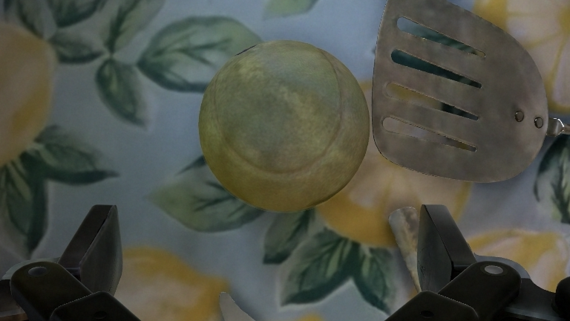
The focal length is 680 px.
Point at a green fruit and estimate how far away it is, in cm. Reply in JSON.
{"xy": [264, 106], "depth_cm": 23.4}
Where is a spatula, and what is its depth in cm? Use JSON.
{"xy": [510, 67], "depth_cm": 28.7}
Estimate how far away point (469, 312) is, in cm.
12.7
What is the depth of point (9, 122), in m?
0.301
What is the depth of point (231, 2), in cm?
29.0
